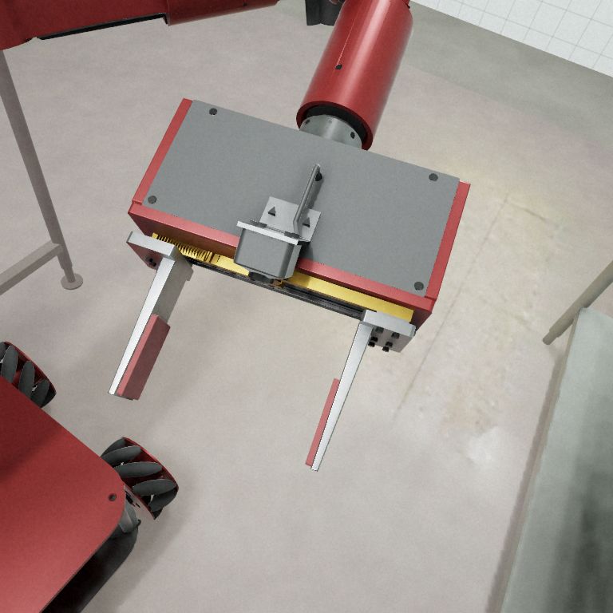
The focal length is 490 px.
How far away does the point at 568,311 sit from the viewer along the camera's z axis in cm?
145.4

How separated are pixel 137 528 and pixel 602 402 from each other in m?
1.104

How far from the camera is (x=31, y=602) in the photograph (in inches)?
27.02

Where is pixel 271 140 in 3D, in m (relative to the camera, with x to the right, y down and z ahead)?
(-0.018, -0.087, 0.257)

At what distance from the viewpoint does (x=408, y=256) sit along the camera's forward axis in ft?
0.781

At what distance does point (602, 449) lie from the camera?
1.129 metres

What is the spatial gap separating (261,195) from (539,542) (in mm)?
1023

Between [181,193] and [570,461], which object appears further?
[570,461]

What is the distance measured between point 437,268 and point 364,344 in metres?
0.051

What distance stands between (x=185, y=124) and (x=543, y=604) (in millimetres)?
1045

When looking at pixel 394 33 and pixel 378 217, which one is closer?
pixel 378 217

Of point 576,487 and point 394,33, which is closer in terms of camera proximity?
point 394,33

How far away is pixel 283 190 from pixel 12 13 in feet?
1.262

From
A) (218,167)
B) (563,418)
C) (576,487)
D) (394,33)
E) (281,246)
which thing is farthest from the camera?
(563,418)

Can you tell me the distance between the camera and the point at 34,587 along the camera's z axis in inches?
27.45

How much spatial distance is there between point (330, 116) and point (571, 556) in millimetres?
1056

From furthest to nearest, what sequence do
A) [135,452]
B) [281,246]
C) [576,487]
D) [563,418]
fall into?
[563,418], [576,487], [135,452], [281,246]

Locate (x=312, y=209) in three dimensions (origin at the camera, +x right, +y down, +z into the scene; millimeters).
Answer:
(3, -49, 246)

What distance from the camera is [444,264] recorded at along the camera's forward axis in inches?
9.31

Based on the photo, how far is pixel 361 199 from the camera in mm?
247

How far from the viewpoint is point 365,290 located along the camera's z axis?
23.4 centimetres

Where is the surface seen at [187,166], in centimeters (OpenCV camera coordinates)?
(-6.1, -7.2, 25.3)

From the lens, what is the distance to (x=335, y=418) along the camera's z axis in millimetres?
225
